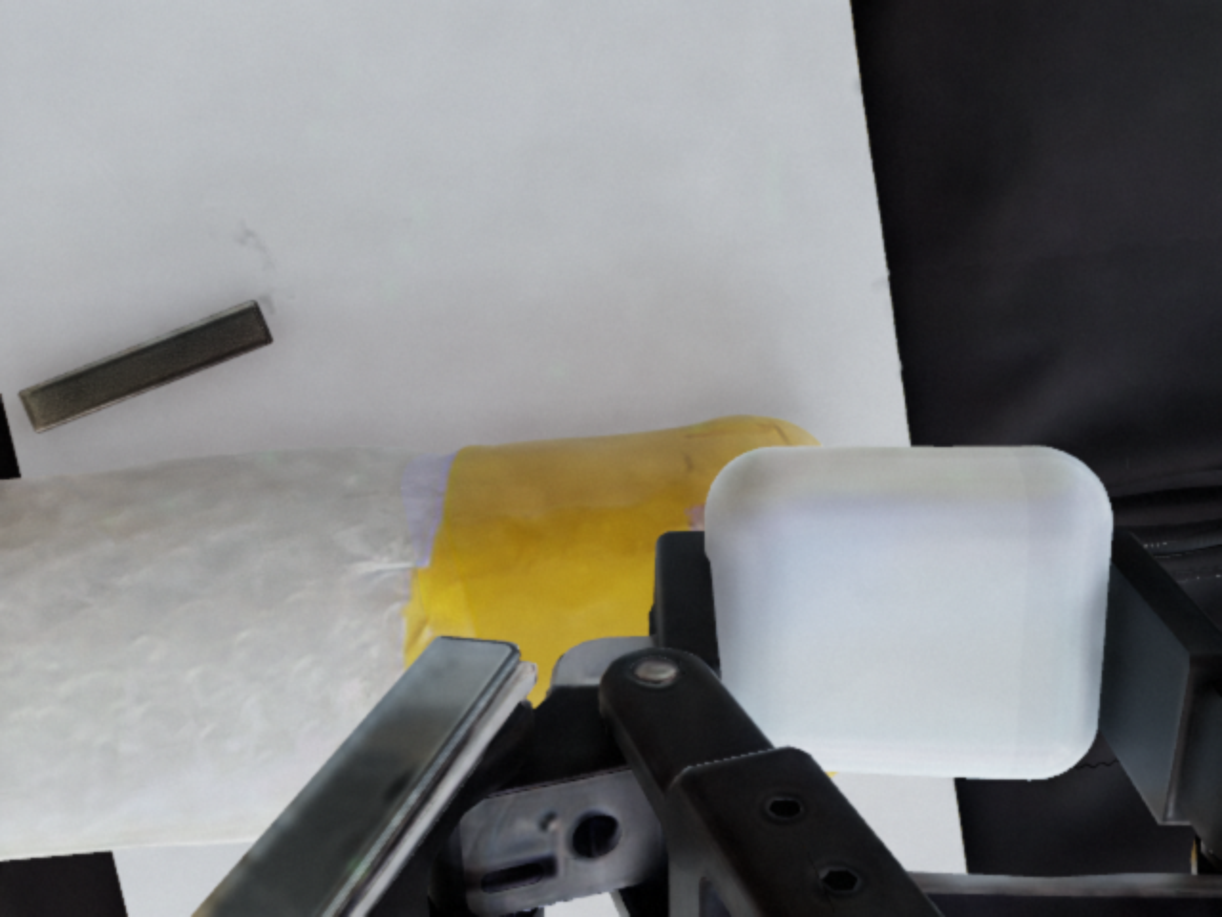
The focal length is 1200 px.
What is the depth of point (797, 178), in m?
0.26
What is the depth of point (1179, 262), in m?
0.25
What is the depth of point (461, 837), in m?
0.12
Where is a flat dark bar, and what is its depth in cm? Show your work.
Location: (77, 388)
Edges: (26, 413), (265, 320)
Size in the image = √((265 - 26)² + (413 - 320)²) = 256 px
Actual size ≈ 5.9 cm
Distance = focal length × actual size / size in the image = 1200 × 5.9 / 256 = 27.7 cm
